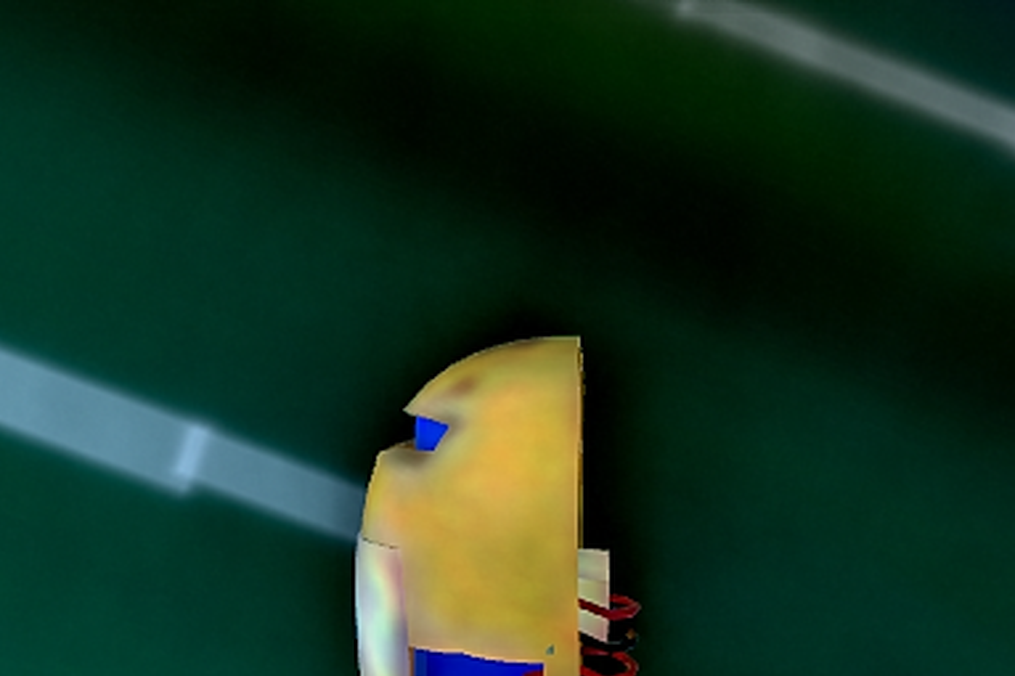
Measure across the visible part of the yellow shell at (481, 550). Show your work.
Actual span ≈ 3.9 cm
Edges: (358, 550), (598, 550)
Span in pixels = 598 − 358 = 240 px
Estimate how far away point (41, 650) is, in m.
0.125
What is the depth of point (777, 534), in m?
0.124
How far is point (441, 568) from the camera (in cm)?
9.7
